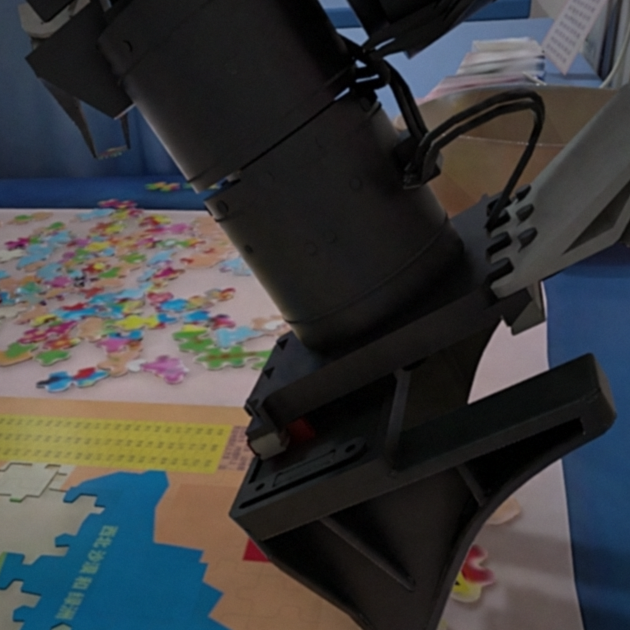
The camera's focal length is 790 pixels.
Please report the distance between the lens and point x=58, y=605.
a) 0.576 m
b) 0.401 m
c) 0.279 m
c
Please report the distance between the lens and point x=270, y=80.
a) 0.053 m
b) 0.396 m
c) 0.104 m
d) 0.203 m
d
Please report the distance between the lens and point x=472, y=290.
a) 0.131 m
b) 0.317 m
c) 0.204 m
c
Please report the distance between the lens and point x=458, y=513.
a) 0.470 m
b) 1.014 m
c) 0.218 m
c
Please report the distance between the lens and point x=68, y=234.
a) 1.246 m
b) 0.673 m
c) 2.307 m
b
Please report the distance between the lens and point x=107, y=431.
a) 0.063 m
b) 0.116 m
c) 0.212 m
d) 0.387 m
d
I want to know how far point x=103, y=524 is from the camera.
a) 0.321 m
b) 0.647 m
a
